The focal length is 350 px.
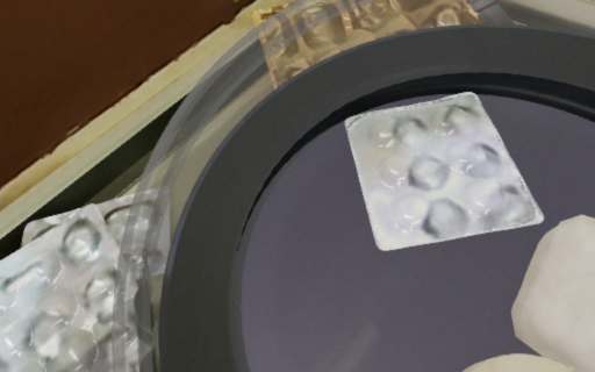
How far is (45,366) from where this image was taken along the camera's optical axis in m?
0.124

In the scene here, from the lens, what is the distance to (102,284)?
5.19 inches

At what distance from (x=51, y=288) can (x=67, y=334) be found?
0.020 m

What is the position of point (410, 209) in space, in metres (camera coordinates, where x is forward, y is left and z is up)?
(0.127, -0.041, -0.009)

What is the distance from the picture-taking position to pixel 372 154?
0.479ft

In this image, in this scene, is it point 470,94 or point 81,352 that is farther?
point 470,94

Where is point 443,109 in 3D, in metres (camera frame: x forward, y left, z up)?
(0.148, -0.061, 0.032)

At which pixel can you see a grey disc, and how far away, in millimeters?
(542, 88), 150 millimeters

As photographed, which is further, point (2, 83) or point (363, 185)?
point (2, 83)

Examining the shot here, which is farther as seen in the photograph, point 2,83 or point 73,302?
point 2,83

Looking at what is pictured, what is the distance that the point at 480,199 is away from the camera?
0.411 ft

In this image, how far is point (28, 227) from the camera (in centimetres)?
16.3

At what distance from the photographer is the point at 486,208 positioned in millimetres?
124

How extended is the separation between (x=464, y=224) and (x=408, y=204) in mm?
20

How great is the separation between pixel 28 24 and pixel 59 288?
267 mm

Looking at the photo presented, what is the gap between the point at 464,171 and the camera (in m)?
0.135

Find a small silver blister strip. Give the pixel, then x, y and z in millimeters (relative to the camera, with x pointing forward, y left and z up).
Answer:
[434,155], at (142, -55, 12)

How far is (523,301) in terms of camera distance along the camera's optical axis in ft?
0.334

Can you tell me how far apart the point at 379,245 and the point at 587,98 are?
0.105m
